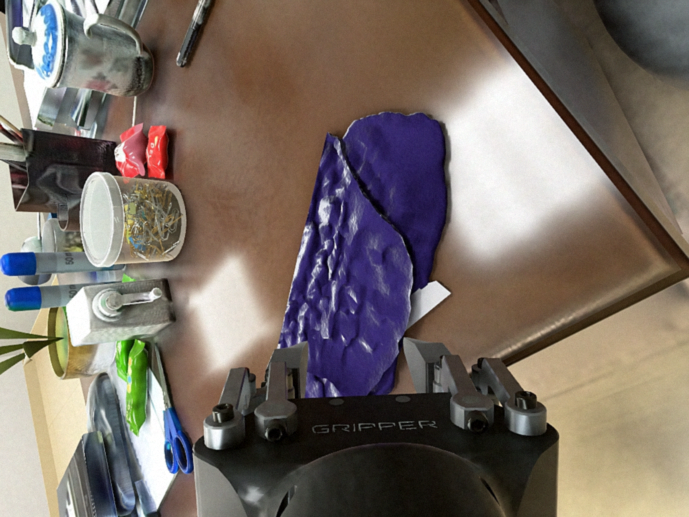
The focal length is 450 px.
camera depth of pixel x=566, y=231: 23 cm
Euclidean distance the wrapped lollipop near x=135, y=158 to the clear plastic container near x=96, y=195: 8 cm
estimated depth of the purple cloth near x=385, y=196: 30 cm
